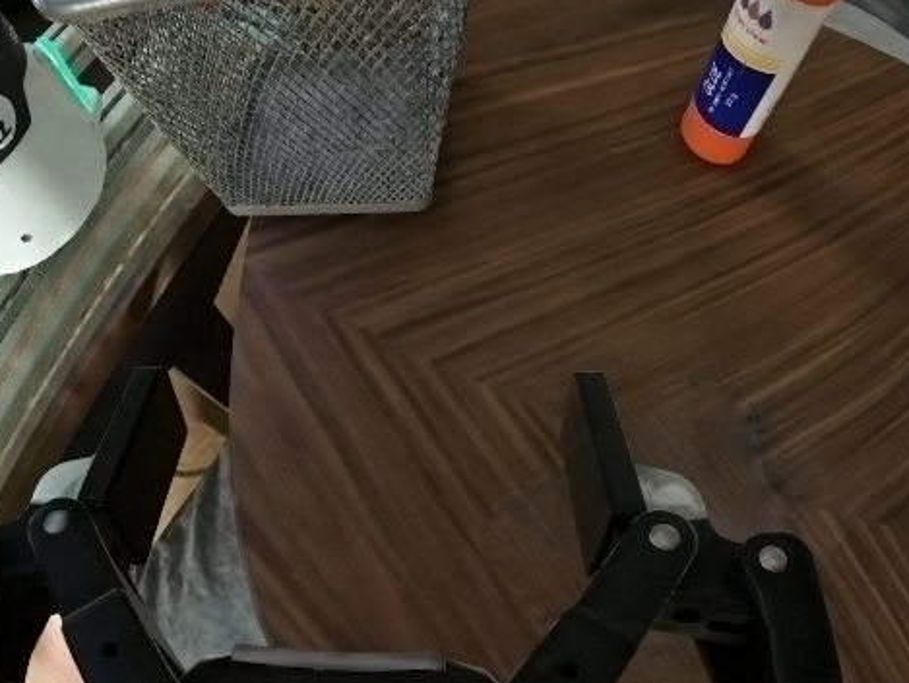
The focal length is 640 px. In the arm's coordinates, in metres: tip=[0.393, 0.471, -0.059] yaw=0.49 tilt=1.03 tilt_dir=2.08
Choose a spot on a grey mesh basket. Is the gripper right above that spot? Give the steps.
Grey mesh basket: at (369, 121)
Going straight down, the gripper lands at: (385, 401)
Error right in the image ≈ -0.001 m
Error up in the image ≈ 0.056 m
Image right, in the arm's axes = (cos(yaw), sin(yaw)) = (cos(0.49), sin(0.49)) = (0.882, 0.471)
Image up, in the arm's axes = (-sin(yaw), cos(yaw)) = (-0.471, 0.882)
Move = error right × image right + error up × image up = -0.001 × (0.882, 0.471) + 0.056 × (-0.471, 0.882) = (-0.027, 0.049) m
New position = tip + move = (0.393, 0.471) + (-0.027, 0.049) = (0.366, 0.520) m
Distance to move = √((-0.027)² + 0.049²) = 0.056 m
Lined up (within 0.02 m)? 0.056 ≥ 0.02, so no
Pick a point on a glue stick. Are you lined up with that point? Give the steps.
Glue stick: at (768, 22)
Going straight down, the gripper lands at: (385, 401)
Error right in the image ≈ 0.110 m
Error up in the image ≈ 0.085 m
Image right, in the arm's axes = (cos(yaw), sin(yaw)) = (cos(0.49), sin(0.49)) = (0.882, 0.471)
Image up, in the arm's axes = (-sin(yaw), cos(yaw)) = (-0.471, 0.882)
Move = error right × image right + error up × image up = 0.110 × (0.882, 0.471) + 0.085 × (-0.471, 0.882) = (0.057, 0.127) m
New position = tip + move = (0.393, 0.471) + (0.057, 0.127) = (0.450, 0.598) m
Distance to move = √(0.057² + 0.127²) = 0.139 m
Lined up (within 0.02 m)? 0.139 ≥ 0.02, so no
